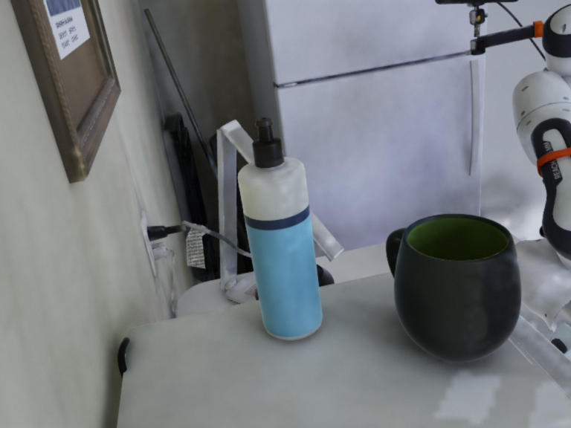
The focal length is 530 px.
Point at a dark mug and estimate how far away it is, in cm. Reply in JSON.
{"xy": [473, 292], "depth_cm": 40.8}
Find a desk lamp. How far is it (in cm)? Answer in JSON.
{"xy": [227, 154], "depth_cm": 102.7}
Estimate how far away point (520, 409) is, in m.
0.410
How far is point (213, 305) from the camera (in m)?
1.143
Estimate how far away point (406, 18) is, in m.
1.666
